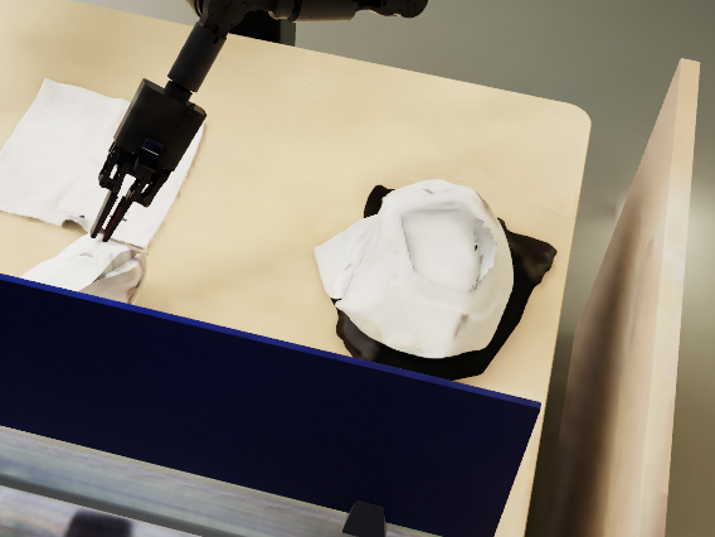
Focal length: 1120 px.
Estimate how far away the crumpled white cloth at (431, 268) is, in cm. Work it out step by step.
Physical span ~ 22.3 cm
Endpoints: (370, 239), (506, 303)
Apparent span = sqrt((506 - 370)**2 + (303 - 239)**2) = 150 px
Depth = focal length * physical span / apparent span = 1120 * 22.3 / 150 = 166.5 cm
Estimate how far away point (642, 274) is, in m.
1.843
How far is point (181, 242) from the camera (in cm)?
175.8
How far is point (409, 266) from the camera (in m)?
1.632
